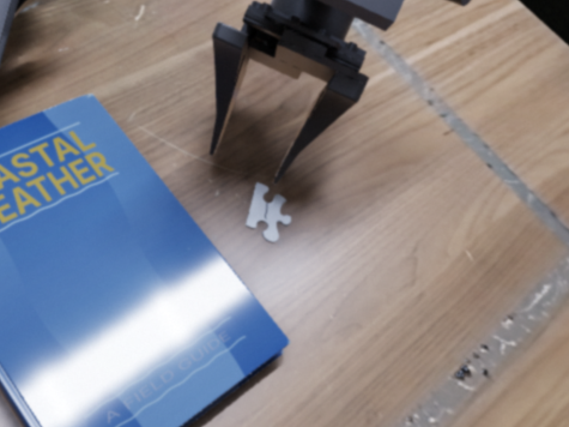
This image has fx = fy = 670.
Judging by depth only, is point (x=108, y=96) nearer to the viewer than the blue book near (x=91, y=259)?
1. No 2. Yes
1. No
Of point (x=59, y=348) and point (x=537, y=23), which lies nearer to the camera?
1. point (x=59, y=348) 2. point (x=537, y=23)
1. point (x=59, y=348)
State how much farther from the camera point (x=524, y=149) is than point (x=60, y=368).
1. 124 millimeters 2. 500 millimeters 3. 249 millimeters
3. 249 millimeters
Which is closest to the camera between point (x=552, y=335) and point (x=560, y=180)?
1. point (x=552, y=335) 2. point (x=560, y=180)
1. point (x=552, y=335)
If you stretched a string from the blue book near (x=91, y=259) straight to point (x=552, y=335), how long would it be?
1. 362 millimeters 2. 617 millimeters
1. 362 millimeters
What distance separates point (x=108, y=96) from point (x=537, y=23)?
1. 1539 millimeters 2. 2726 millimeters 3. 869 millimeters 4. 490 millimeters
4. 490 millimeters
